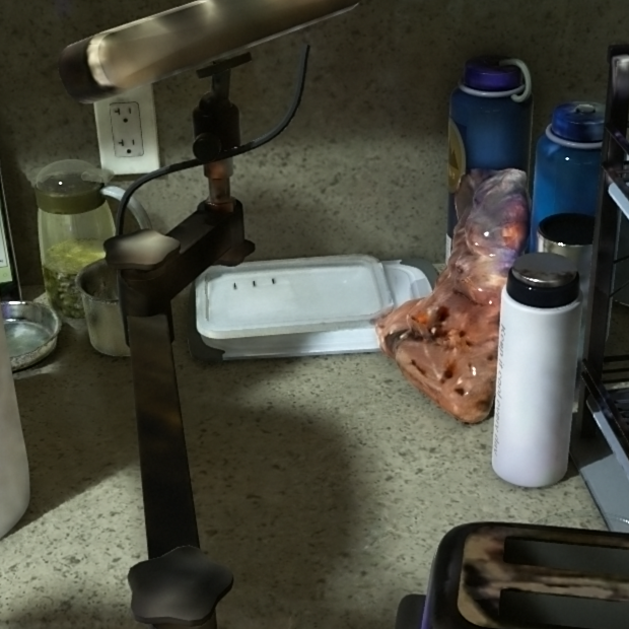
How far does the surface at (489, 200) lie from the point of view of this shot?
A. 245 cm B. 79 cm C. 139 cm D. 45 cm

C

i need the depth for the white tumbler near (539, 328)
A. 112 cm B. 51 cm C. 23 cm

A

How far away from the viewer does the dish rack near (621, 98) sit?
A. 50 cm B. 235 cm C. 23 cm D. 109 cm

D

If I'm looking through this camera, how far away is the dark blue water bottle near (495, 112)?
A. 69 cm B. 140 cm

B

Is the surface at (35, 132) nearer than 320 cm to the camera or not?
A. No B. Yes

B

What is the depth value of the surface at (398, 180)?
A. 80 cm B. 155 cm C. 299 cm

B

